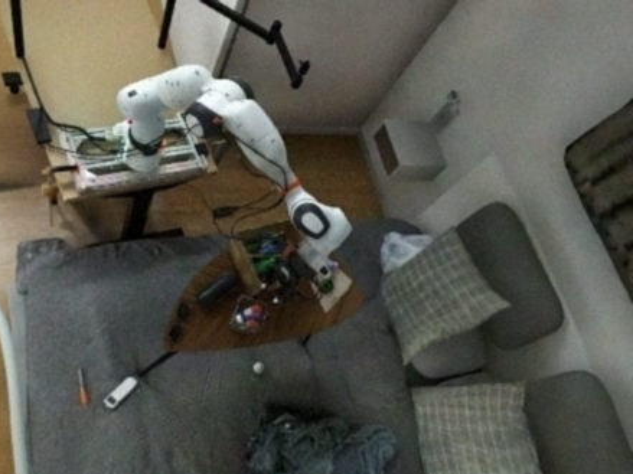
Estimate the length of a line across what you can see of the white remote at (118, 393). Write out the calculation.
True size ≈ 13.9 cm
Edge pixels: (106, 405), (135, 379)
Size in the image = √((135 − 106)² + (405 − 379)²) = 39 px
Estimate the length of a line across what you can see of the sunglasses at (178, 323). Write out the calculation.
True size ≈ 13.0 cm
Edge pixels: (172, 341), (187, 304)
Size in the image = √((187 − 172)² + (341 − 304)²) = 40 px
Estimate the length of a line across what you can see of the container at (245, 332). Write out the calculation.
True size ≈ 11.9 cm
Edge pixels: (243, 333), (255, 298)
Size in the image = √((255 − 243)² + (333 − 298)²) = 37 px
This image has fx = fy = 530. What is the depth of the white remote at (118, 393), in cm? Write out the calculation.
Distance from the camera = focal length × true size / size in the image = 530 × 13.9 / 39 = 188.9 cm
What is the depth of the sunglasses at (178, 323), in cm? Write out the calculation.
Distance from the camera = focal length × true size / size in the image = 530 × 13.0 / 40 = 172.2 cm
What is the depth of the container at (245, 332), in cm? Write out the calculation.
Distance from the camera = focal length × true size / size in the image = 530 × 11.9 / 37 = 170.5 cm
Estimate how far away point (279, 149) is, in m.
1.433
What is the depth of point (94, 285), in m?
2.084
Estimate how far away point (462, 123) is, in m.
2.739
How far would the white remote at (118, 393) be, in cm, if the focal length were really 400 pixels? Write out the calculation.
Distance from the camera = focal length × true size / size in the image = 400 × 13.9 / 39 = 142.6 cm
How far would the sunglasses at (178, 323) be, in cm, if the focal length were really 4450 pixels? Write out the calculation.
Distance from the camera = focal length × true size / size in the image = 4450 × 13.0 / 40 = 1446.2 cm
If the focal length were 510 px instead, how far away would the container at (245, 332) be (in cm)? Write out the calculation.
Distance from the camera = focal length × true size / size in the image = 510 × 11.9 / 37 = 164.0 cm
